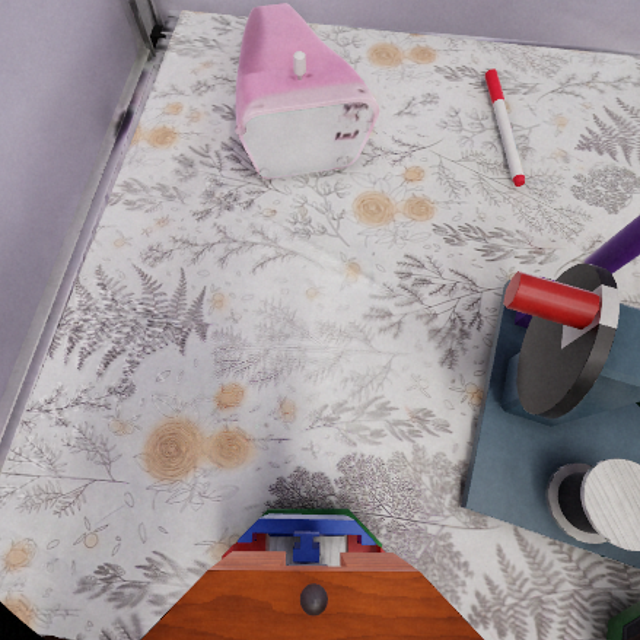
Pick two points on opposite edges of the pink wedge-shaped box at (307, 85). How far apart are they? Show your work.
True span ~ 10.3 cm
Endpoints: (236, 96), (361, 78)
Span in pixels = sqrt((361 - 236)**2 + (96 - 78)**2) = 126 px
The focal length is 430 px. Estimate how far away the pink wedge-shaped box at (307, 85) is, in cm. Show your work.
Depth = focal length * true span / span in pixels = 430 * 10.3 / 126 = 35.2 cm
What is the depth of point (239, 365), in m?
0.343
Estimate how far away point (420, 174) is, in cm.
41.2
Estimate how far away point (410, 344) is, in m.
0.349
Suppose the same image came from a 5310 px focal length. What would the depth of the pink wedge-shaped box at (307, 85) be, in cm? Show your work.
Depth = focal length * true span / span in pixels = 5310 * 10.3 / 126 = 434.1 cm
